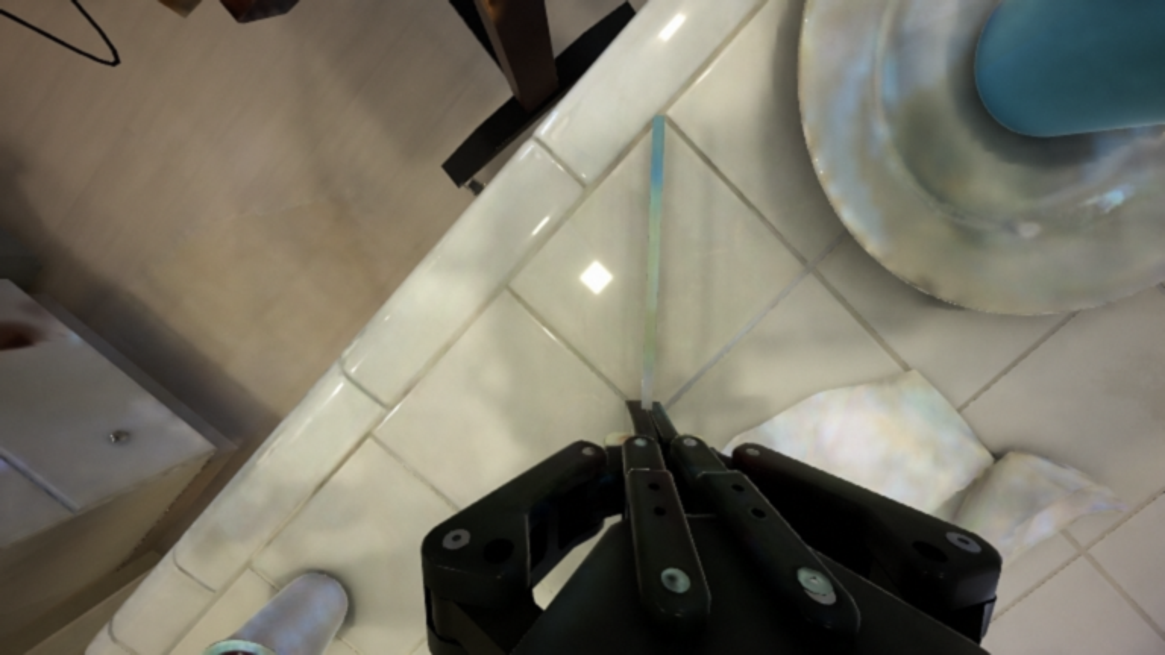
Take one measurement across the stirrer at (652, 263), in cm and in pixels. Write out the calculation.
Physical size ≈ 12.0 cm
Endpoints: (647, 410), (659, 115)
Apparent size = sqrt((659 - 647)^2 + (410 - 115)^2) = 295 px
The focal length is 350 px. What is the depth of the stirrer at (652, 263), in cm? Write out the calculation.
Distance from the camera = focal length * physical size / apparent size = 350 * 12.0 / 295 = 14.2 cm
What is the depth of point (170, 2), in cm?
29.2
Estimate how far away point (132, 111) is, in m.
1.06
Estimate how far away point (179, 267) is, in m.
1.12
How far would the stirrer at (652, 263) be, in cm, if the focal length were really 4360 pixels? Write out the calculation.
Distance from the camera = focal length * physical size / apparent size = 4360 * 12.0 / 295 = 177.4 cm
